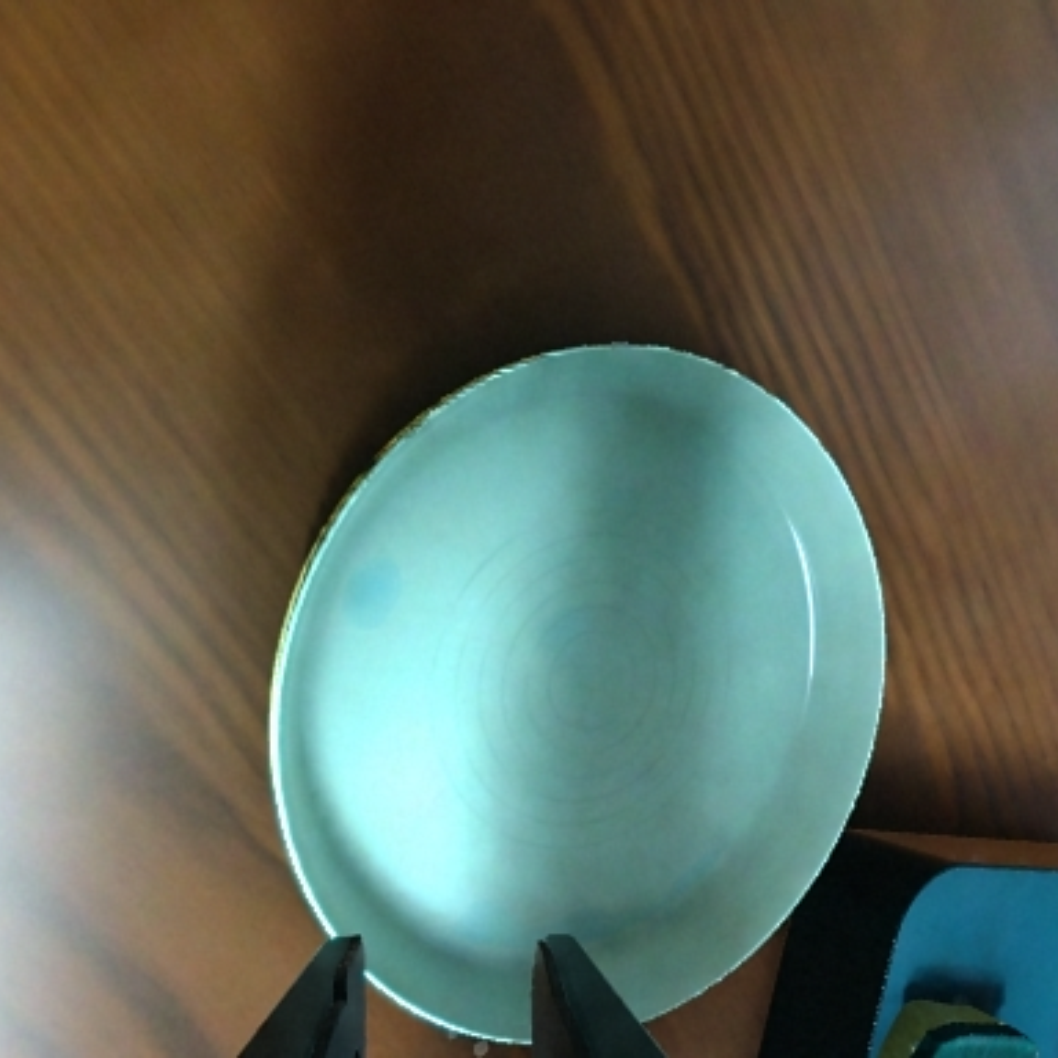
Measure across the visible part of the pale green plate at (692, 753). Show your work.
Actual size ≈ 18.7 cm
Edges: (419, 1013), (738, 375)
Size in pixels = √((738 - 419)² + (1013 - 375)²) = 713 px
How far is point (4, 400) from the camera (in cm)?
16.8
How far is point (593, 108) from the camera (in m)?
0.21
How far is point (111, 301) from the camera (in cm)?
17.4
